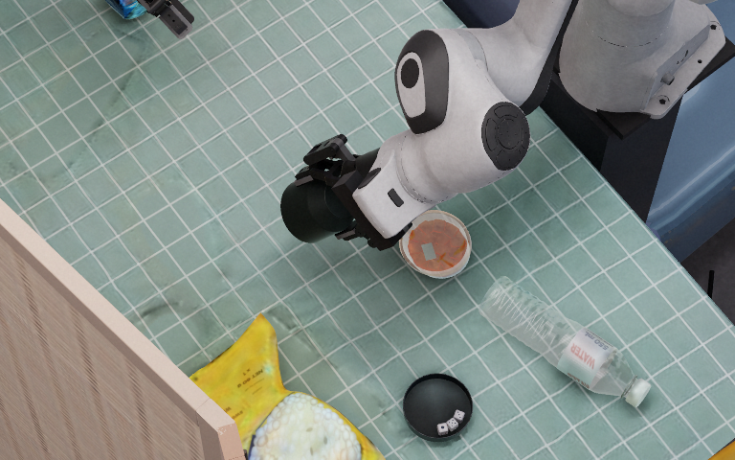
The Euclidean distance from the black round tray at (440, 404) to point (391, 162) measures 1.2 feet.
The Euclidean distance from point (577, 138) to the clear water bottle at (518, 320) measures 1.2 feet.
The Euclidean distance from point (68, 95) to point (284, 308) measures 1.3 feet.
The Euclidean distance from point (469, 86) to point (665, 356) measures 1.7 feet.
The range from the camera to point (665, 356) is 8.9 feet.
